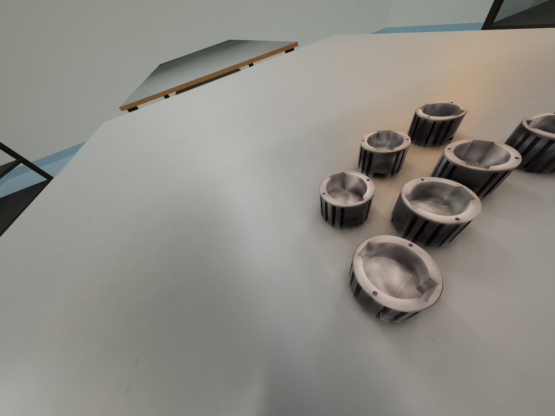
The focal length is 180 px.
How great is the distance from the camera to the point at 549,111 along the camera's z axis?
0.228 meters

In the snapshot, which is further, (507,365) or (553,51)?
(553,51)

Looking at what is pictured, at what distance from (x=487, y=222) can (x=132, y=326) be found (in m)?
0.341

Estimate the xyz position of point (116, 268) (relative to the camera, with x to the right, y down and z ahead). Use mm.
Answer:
(-200, 76, 219)

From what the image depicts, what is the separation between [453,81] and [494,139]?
0.205m

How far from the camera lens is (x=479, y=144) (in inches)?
6.84

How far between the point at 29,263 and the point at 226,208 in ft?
1.026

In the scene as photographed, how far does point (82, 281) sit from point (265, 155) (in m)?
0.303

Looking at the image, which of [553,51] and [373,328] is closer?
[373,328]

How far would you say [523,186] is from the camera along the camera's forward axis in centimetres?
17.1

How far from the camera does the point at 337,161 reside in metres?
0.258

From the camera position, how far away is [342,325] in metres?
0.133

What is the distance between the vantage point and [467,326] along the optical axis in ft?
0.385

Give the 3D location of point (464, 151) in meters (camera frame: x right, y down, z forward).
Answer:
(0.192, -0.058, 0.181)

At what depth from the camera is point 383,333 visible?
0.125 metres

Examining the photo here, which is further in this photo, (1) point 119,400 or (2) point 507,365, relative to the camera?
(1) point 119,400

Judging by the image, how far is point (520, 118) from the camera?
232 millimetres
